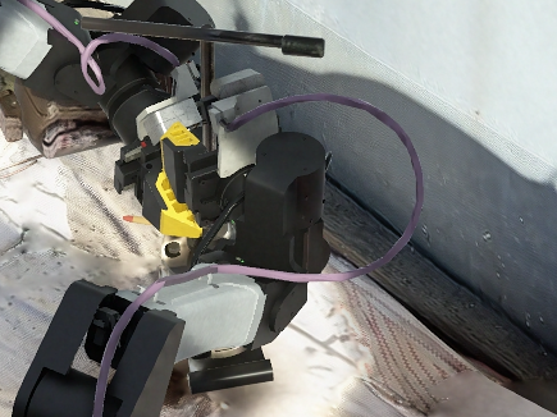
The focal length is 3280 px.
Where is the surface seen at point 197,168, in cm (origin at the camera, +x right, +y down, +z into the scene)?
(-6.8, -3.4, 275.2)

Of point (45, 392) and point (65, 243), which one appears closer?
point (45, 392)

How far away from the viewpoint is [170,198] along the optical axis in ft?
9.614

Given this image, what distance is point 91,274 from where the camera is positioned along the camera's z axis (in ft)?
10.240

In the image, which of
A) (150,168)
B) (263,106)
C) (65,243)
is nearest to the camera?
(263,106)

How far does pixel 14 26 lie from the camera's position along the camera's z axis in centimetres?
289.7

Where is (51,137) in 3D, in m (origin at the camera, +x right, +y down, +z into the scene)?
(-0.220, -0.069, 3.190)

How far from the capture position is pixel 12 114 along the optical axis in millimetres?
3204

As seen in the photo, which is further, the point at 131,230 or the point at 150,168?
the point at 131,230

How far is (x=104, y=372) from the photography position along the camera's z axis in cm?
241.2

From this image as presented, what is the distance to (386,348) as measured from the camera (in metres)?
3.053

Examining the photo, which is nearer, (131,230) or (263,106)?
(263,106)

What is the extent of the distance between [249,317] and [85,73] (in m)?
0.381

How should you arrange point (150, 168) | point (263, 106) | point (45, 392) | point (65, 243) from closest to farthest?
point (45, 392) → point (263, 106) → point (150, 168) → point (65, 243)

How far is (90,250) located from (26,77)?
270mm

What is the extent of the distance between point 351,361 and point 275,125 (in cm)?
38.0

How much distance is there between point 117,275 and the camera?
312.0 cm

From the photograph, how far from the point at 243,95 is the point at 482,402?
450mm

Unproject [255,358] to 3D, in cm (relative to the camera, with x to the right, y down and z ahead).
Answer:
(-2.1, 13.8, 300.6)

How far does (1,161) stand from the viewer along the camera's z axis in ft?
10.621

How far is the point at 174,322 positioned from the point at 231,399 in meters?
0.570

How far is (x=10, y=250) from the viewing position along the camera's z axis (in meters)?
3.145
